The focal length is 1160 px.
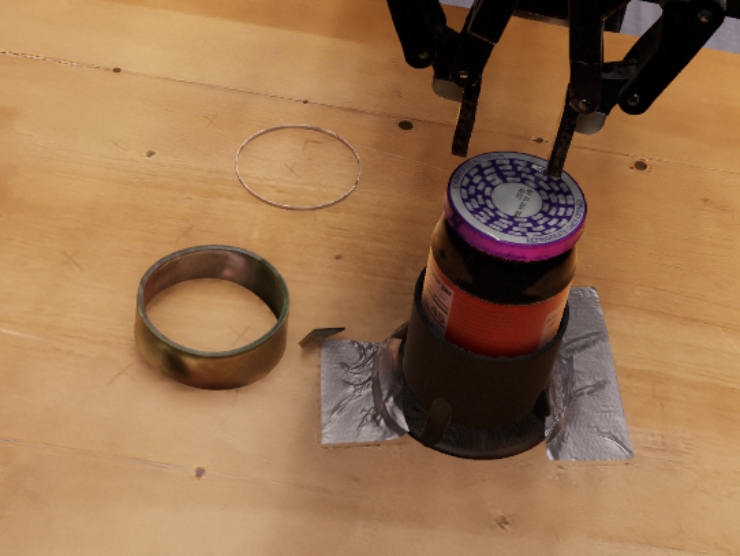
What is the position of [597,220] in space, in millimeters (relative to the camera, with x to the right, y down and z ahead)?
(144, -36, 733)

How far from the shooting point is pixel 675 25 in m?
0.44

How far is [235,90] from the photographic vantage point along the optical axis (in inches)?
31.14

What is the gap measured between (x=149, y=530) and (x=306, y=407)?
0.11 meters

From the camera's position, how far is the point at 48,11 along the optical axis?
83.3 cm

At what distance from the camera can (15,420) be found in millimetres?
594

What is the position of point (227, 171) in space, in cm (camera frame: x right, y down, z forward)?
(-8.9, -6.6, 73.5)

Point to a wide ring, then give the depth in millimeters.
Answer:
[227,369], 606 millimeters

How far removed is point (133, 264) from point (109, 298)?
0.03 metres

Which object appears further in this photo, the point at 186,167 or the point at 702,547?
the point at 186,167

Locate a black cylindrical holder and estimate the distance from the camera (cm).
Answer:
[453, 405], 59.1 cm

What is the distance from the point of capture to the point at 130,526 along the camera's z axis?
55.6 centimetres

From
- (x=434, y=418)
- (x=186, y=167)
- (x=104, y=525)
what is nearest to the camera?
(x=104, y=525)

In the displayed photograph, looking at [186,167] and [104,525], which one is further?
[186,167]

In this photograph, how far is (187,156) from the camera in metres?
0.74

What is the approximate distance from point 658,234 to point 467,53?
0.30 meters

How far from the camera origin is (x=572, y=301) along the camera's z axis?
0.68m

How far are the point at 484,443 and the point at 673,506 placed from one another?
0.10 m

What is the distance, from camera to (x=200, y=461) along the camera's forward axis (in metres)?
0.58
